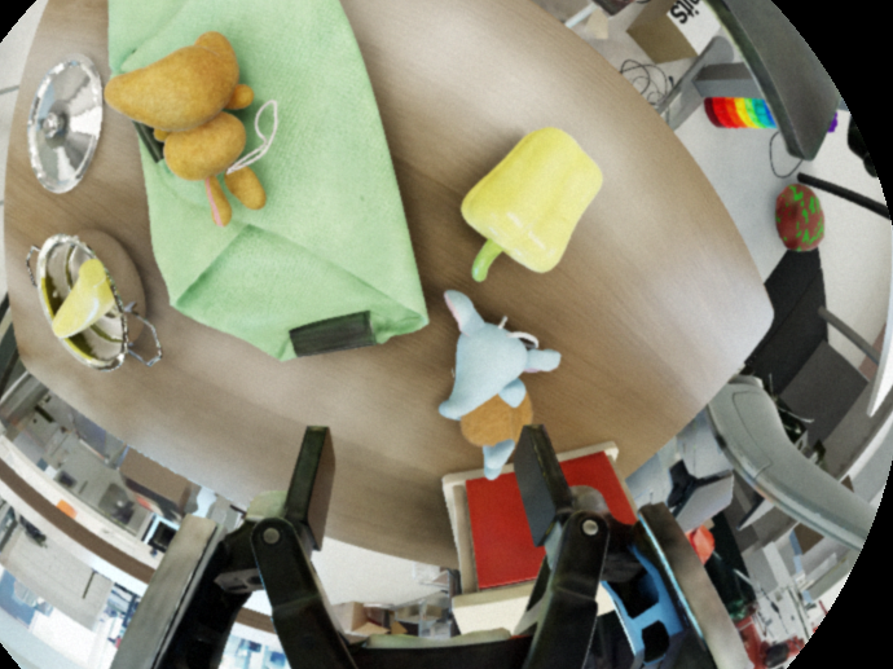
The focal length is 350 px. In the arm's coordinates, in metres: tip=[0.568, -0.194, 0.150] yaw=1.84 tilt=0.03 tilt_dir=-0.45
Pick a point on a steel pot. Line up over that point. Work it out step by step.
Steel pot: at (100, 344)
Where the gripper would land: (420, 325)
Gap right in the picture ≈ -0.237 m
Gap up in the picture ≈ -0.010 m
Picture right, in the arm's axes = (cos(yaw), sin(yaw)) = (cos(1.84), sin(1.84)) = (-0.266, 0.964)
Picture up, in the arm's axes = (-sin(yaw), cos(yaw)) = (-0.964, -0.266)
Move = gap right * picture right + gap up * picture up = -0.237 * (-0.266, 0.964) + (-0.010) * (-0.964, -0.266) = (0.073, -0.226) m
New position = tip + move = (0.568, -0.194) + (0.073, -0.226) = (0.641, -0.420) m
Distance to move = sqrt(0.073^2 + (-0.226)^2) = 0.237 m
Already lined up (within 0.02 m)? 0.237 >= 0.02, so no
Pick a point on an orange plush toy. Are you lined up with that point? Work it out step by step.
Orange plush toy: at (183, 86)
Where the gripper would land: (420, 325)
Gap right in the picture ≈ -0.081 m
Gap up in the picture ≈ 0.124 m
Picture right, in the arm's axes = (cos(yaw), sin(yaw)) = (cos(1.84), sin(1.84)) = (-0.266, 0.964)
Picture up, in the arm's axes = (-sin(yaw), cos(yaw)) = (-0.964, -0.266)
Move = gap right * picture right + gap up * picture up = -0.081 * (-0.266, 0.964) + 0.124 * (-0.964, -0.266) = (-0.098, -0.111) m
New position = tip + move = (0.568, -0.194) + (-0.098, -0.111) = (0.470, -0.305) m
Distance to move = sqrt((-0.098)^2 + (-0.111)^2) = 0.148 m
Lined up (within 0.02 m)? 0.148 >= 0.02, so no
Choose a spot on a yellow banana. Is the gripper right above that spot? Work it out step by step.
Yellow banana: at (71, 317)
Where the gripper would land: (420, 325)
Gap right in the picture ≈ -0.232 m
Gap up in the picture ≈ 0.024 m
Picture right, in the arm's axes = (cos(yaw), sin(yaw)) = (cos(1.84), sin(1.84)) = (-0.266, 0.964)
Picture up, in the arm's axes = (-sin(yaw), cos(yaw)) = (-0.964, -0.266)
Move = gap right * picture right + gap up * picture up = -0.232 * (-0.266, 0.964) + 0.024 * (-0.964, -0.266) = (0.039, -0.230) m
New position = tip + move = (0.568, -0.194) + (0.039, -0.230) = (0.607, -0.424) m
Distance to move = sqrt(0.039^2 + (-0.230)^2) = 0.233 m
Lined up (within 0.02 m)? 0.233 >= 0.02, so no
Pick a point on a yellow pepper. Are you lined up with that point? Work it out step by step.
Yellow pepper: at (542, 177)
Where the gripper would land: (420, 325)
Gap right in the picture ≈ 0.043 m
Gap up in the picture ≈ 0.085 m
Picture right, in the arm's axes = (cos(yaw), sin(yaw)) = (cos(1.84), sin(1.84)) = (-0.266, 0.964)
Picture up, in the arm's axes = (-sin(yaw), cos(yaw)) = (-0.964, -0.266)
Move = gap right * picture right + gap up * picture up = 0.043 * (-0.266, 0.964) + 0.085 * (-0.964, -0.266) = (-0.093, 0.019) m
New position = tip + move = (0.568, -0.194) + (-0.093, 0.019) = (0.475, -0.175) m
Distance to move = sqrt((-0.093)^2 + 0.019^2) = 0.095 m
Lined up (within 0.02 m)? 0.095 >= 0.02, so no
